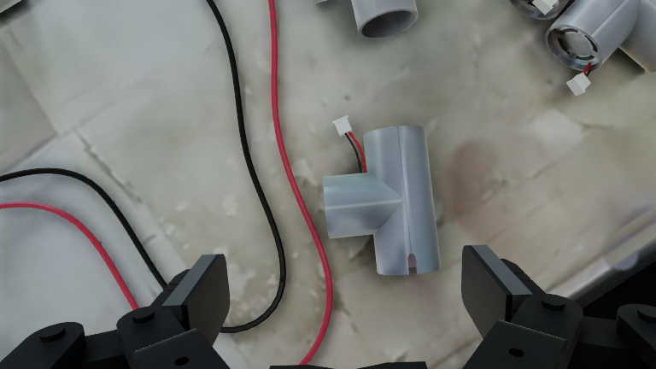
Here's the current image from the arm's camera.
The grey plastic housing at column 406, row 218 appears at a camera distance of 20 centimeters.
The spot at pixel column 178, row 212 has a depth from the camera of 24 centimeters.
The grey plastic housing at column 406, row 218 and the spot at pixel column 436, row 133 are 6 centimeters apart.
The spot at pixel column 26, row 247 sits 25 centimeters from the camera.
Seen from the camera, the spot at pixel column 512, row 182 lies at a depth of 24 centimeters.
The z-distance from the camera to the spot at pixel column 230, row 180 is 24 centimeters.
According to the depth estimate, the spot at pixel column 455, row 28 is 24 centimeters from the camera.
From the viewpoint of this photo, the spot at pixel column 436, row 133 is 24 centimeters away.
